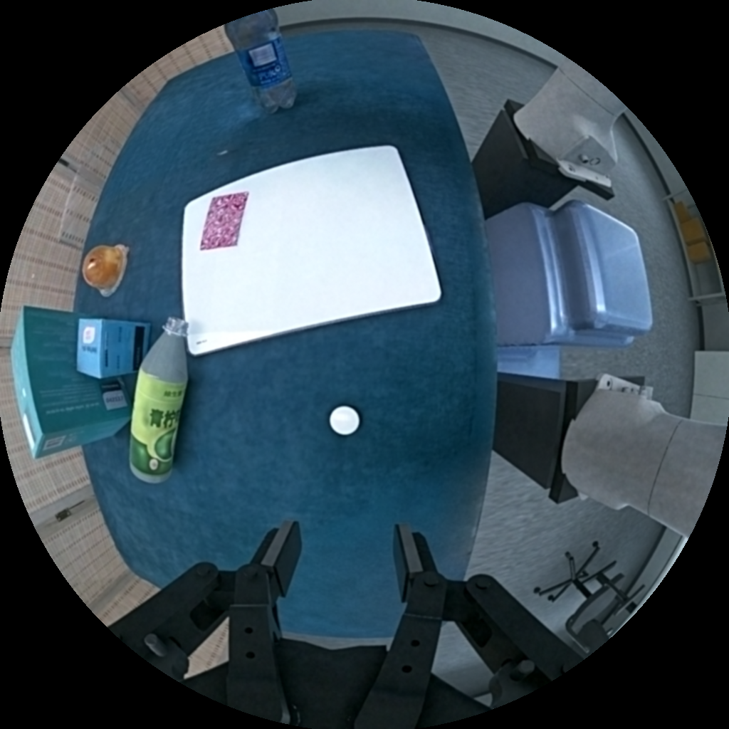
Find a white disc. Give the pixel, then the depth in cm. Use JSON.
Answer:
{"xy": [349, 417], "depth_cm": 24.4}

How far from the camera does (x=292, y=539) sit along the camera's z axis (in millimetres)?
96

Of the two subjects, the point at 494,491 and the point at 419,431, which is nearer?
the point at 419,431

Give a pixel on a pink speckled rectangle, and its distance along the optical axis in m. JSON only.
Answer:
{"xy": [225, 225], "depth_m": 0.242}

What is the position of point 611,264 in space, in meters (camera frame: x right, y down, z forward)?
(0.356, -0.144, 0.220)

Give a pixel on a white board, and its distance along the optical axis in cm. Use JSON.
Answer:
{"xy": [302, 243], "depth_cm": 24.4}

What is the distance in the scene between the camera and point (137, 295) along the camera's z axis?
9.88 inches

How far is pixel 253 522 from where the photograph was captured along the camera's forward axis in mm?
261

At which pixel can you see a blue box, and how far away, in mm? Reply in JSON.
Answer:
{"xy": [97, 342], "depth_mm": 169}

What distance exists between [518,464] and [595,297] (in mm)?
283

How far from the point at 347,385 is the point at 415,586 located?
0.665 ft

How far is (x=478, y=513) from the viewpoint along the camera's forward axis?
260mm

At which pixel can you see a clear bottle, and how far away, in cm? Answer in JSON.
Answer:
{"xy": [280, 89], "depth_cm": 19.3}

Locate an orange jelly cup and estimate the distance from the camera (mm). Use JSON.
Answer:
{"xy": [109, 272], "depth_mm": 225}

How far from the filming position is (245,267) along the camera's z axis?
0.804ft

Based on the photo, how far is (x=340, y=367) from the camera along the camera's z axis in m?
0.254

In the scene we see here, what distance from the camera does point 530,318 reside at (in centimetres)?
33.8

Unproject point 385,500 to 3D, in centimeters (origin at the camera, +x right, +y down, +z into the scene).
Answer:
(2.4, 15.5, 25.9)

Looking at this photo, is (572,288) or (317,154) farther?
(572,288)

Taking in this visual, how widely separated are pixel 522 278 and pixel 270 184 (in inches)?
15.53

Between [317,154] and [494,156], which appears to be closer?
[317,154]

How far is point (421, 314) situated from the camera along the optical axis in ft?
0.829

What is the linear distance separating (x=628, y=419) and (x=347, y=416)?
31.5 centimetres
